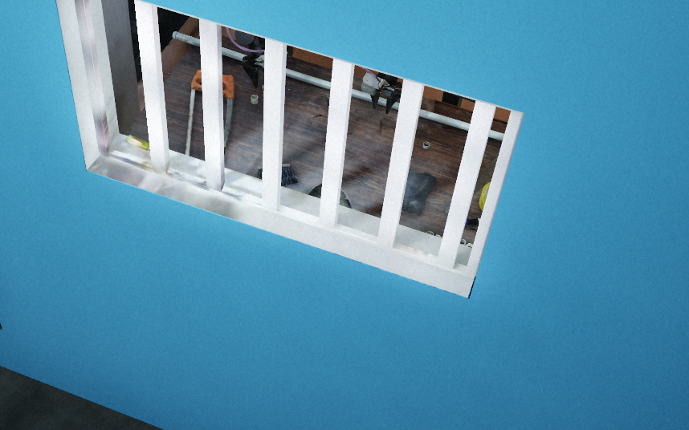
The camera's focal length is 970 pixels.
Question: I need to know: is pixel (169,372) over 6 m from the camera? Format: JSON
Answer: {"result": false}

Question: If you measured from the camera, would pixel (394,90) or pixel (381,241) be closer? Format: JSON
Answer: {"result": "pixel (381,241)"}

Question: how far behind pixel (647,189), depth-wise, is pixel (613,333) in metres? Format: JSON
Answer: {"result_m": 0.32}

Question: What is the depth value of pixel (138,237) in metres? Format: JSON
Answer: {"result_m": 2.51}

